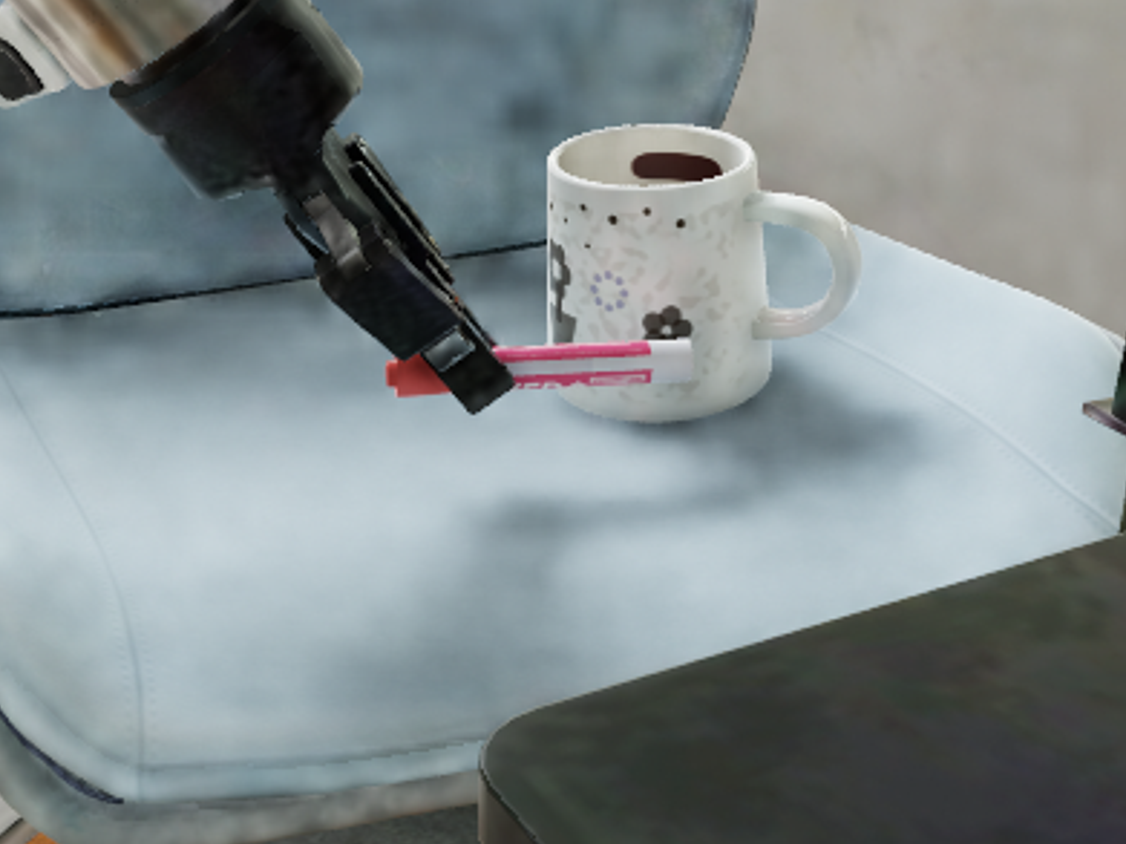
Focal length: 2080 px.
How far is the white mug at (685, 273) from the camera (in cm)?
87.4
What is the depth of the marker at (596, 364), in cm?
82.1
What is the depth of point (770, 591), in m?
0.75
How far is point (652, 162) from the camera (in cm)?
91.6
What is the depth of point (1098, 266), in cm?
187.4
